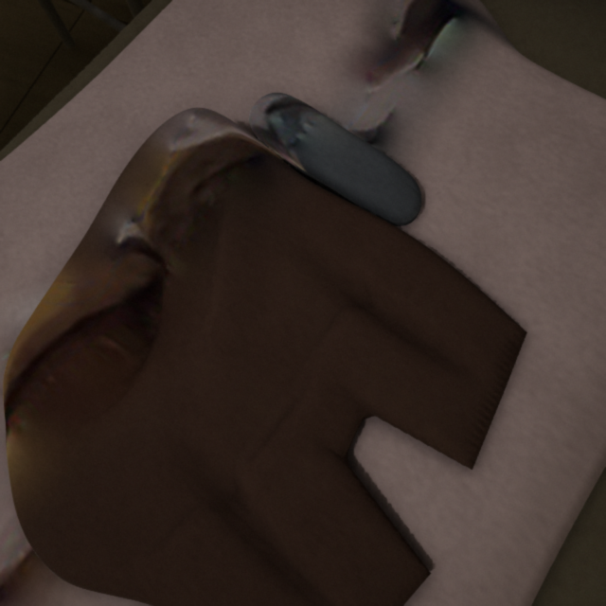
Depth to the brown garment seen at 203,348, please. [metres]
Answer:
About 0.336 m.
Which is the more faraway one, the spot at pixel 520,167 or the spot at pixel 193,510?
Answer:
The spot at pixel 520,167 is farther.
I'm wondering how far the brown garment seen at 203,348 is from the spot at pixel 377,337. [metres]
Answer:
0.129 m
